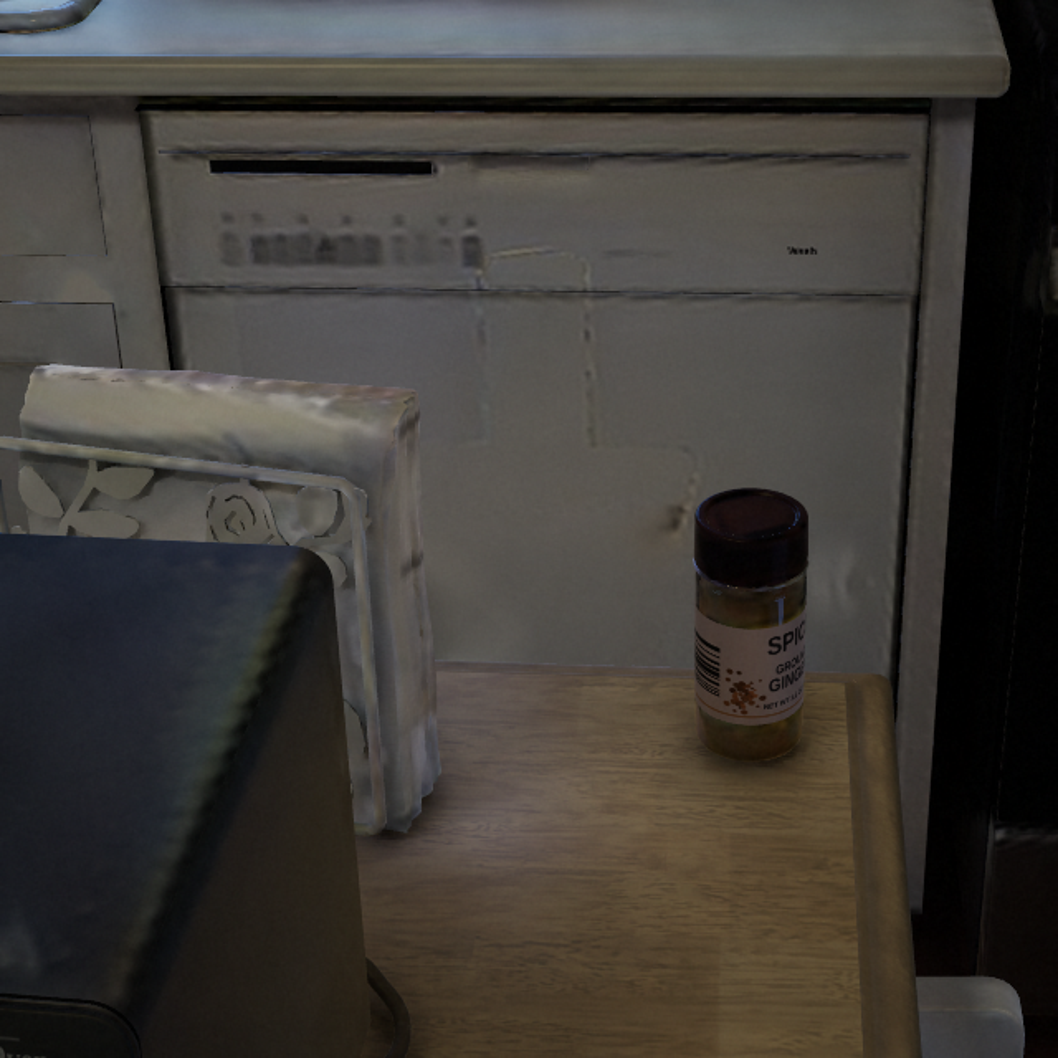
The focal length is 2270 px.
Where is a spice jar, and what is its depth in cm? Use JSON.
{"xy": [738, 681], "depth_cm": 89.3}
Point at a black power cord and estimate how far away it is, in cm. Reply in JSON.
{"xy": [387, 994], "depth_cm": 78.2}
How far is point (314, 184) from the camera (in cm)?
180.2
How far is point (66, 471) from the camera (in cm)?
83.7
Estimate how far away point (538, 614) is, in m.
1.99
